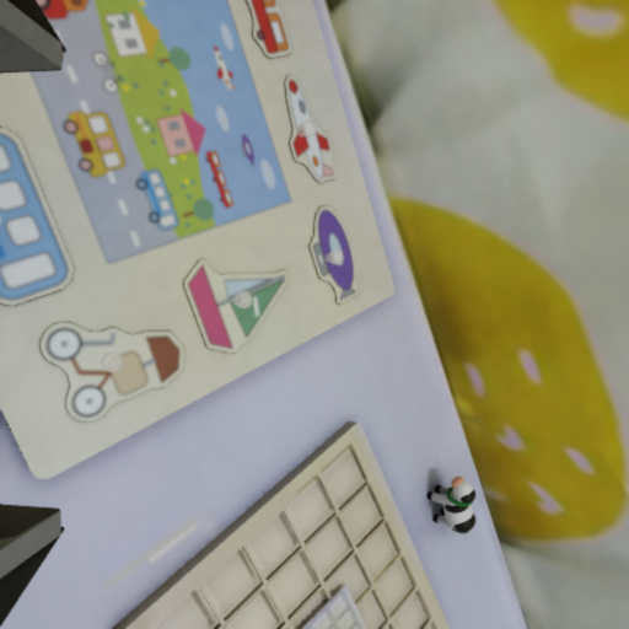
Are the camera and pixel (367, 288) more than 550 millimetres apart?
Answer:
no
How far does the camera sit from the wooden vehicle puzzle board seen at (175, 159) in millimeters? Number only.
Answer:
265
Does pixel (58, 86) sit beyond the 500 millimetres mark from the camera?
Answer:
no
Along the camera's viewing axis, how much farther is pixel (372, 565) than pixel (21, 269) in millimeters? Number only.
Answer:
117
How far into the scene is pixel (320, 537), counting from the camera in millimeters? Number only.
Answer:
317
